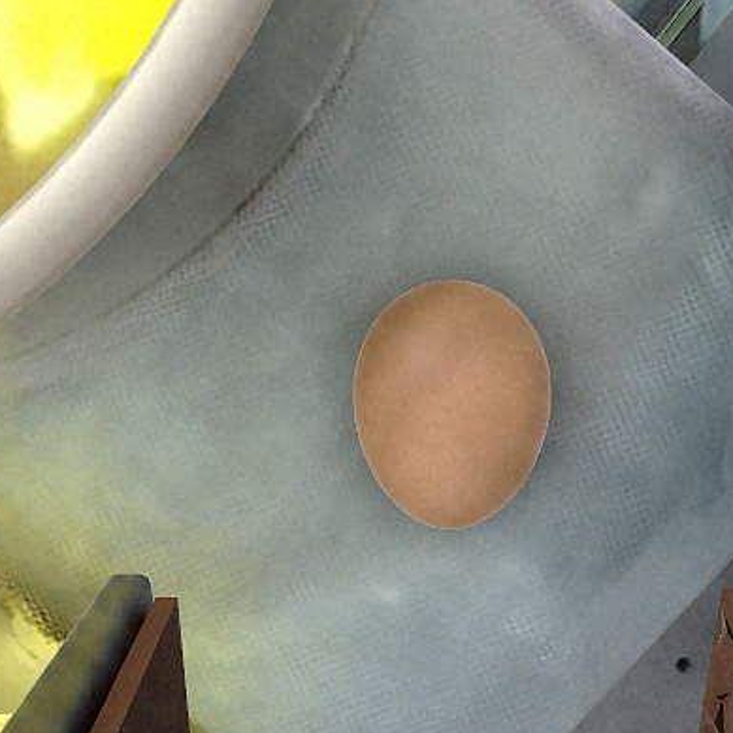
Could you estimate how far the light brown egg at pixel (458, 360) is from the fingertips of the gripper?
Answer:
8.1 cm
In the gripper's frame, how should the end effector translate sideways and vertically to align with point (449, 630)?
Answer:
Right: 0.8 cm, down: 6.8 cm
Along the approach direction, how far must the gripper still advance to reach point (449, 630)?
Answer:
10.4 cm
